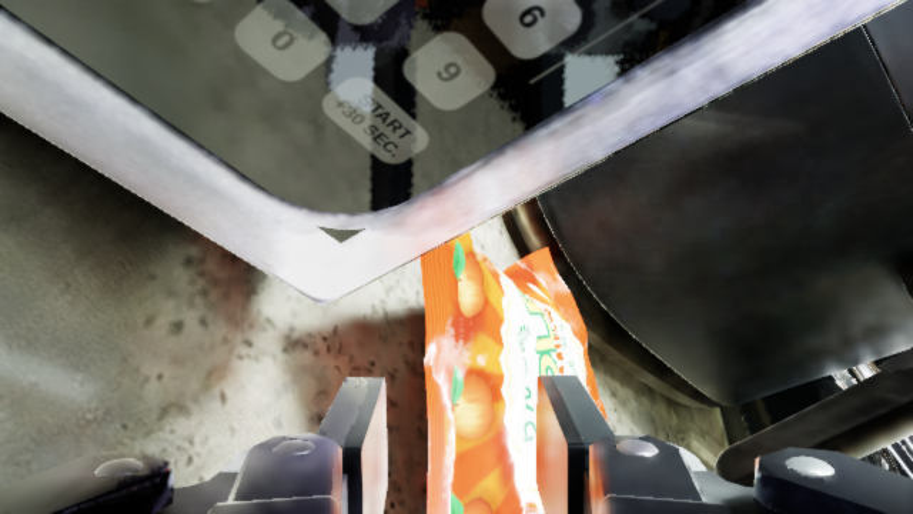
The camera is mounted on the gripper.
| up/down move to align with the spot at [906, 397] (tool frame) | Down 0.032 m |
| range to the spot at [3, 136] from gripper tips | 0.111 m |
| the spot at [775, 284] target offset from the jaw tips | Right 0.135 m, then up 0.006 m, then forward 0.162 m |
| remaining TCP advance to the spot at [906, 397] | 0.127 m |
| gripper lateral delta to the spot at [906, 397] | Right 0.170 m |
